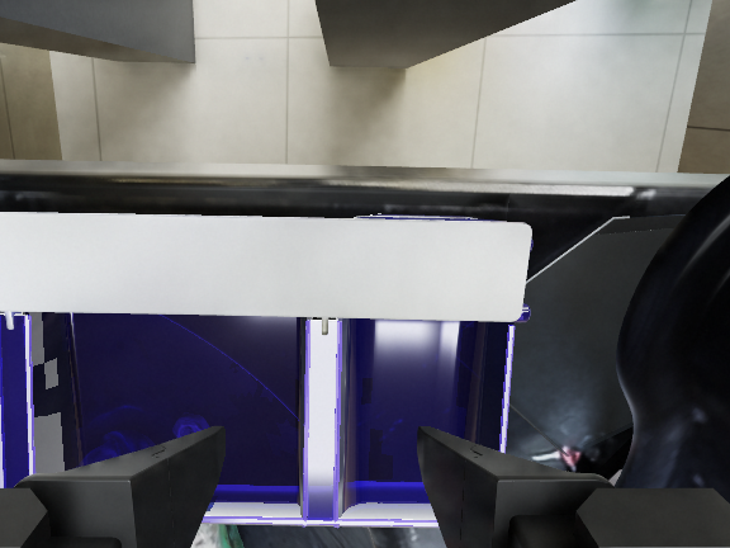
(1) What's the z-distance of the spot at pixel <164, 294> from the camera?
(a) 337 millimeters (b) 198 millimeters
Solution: (b)
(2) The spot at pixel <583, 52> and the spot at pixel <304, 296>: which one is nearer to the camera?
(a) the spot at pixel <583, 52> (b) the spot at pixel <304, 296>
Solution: (b)
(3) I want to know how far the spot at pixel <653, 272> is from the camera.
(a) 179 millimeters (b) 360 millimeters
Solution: (a)
